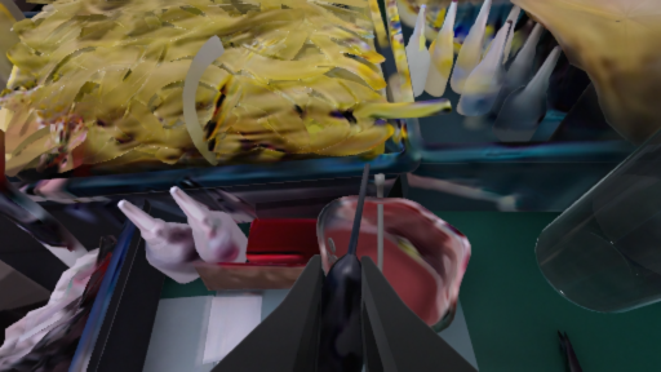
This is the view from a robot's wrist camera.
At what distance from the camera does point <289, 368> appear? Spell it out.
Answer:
Five centimetres
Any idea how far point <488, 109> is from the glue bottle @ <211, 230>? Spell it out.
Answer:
Twenty-nine centimetres
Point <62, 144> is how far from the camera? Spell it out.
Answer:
Twenty centimetres
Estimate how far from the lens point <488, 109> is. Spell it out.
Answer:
Thirty-one centimetres
